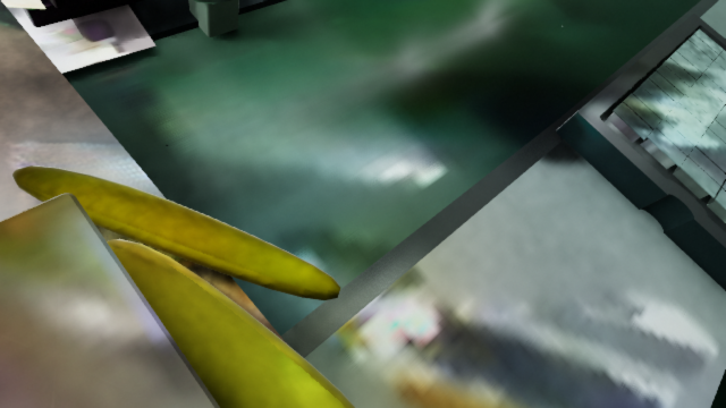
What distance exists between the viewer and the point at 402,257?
48.6 centimetres

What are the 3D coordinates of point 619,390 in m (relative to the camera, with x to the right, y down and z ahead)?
(0.304, 0.221, 0.487)

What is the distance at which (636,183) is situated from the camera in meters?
0.623

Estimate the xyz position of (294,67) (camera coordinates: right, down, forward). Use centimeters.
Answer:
(-9.9, -19.7, 59.4)

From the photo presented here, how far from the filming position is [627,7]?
983 millimetres

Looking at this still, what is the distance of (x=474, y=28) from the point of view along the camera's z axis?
2.509 ft

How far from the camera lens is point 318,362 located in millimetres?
407

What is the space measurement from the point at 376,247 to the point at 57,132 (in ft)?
1.094

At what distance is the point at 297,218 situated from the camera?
48.6 centimetres

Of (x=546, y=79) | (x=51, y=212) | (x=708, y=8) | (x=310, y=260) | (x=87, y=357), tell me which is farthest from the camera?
(x=708, y=8)

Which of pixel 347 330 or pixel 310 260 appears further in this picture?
pixel 310 260

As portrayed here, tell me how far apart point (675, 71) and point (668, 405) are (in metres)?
0.591

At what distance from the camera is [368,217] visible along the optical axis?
0.514 meters

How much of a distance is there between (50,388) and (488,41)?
78.2 cm

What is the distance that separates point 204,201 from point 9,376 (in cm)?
28.8

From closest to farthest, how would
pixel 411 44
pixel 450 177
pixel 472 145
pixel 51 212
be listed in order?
pixel 51 212 → pixel 450 177 → pixel 472 145 → pixel 411 44

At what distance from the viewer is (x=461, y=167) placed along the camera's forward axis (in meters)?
0.596

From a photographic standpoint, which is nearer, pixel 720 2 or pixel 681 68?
pixel 681 68

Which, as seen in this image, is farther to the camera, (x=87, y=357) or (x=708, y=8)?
(x=708, y=8)

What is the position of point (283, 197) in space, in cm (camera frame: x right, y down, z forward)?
(-9.6, -0.7, 49.3)

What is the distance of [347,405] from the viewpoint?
0.272 meters

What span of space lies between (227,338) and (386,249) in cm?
26.6

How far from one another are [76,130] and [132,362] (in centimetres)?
25.2
